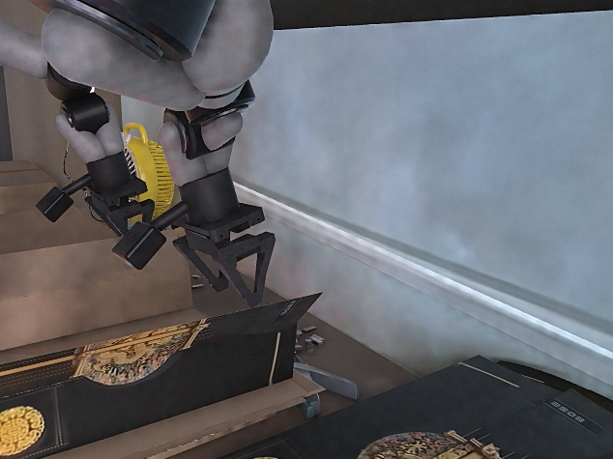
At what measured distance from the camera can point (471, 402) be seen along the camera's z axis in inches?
25.52

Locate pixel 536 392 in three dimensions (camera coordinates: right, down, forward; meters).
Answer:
(0.245, 0.174, 0.661)

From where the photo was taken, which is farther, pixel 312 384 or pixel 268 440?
pixel 312 384

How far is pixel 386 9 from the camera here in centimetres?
89.8

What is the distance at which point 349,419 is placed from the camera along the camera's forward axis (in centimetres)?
62.2

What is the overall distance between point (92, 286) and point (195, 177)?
0.391 meters

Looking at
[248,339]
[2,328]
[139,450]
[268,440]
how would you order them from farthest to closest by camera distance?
[2,328], [248,339], [139,450], [268,440]

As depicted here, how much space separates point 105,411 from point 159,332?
0.118 metres

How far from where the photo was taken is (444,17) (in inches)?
31.88

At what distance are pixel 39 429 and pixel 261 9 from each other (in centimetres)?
49.1

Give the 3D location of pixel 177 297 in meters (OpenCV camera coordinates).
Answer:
(-0.209, 0.110, 1.003)

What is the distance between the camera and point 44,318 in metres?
0.886

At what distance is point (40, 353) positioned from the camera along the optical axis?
854 millimetres

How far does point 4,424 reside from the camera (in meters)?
0.590

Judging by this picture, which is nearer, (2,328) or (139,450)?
(139,450)

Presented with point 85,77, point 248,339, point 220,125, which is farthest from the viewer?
point 248,339

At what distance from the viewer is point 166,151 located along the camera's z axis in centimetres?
59.1

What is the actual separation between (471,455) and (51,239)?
3.919 ft

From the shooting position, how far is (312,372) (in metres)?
0.863

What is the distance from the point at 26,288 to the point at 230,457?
0.465 metres

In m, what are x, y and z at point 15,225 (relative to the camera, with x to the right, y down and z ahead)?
(-0.739, -0.010, 1.577)

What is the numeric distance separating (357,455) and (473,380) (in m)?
0.194

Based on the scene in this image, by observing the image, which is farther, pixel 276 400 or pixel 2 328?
pixel 2 328
